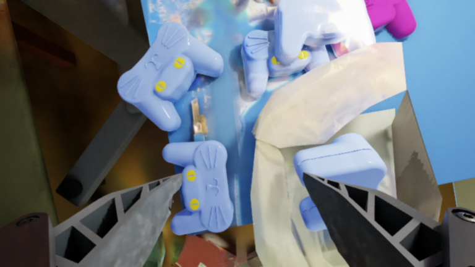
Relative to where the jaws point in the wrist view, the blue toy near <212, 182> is 7.7 centimeters down.
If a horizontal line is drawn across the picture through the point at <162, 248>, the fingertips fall above it.
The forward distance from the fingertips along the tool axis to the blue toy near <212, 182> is 13.1 centimeters.
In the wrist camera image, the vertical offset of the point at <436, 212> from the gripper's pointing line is 10.4 centimeters down.
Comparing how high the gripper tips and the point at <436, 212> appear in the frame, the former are higher.
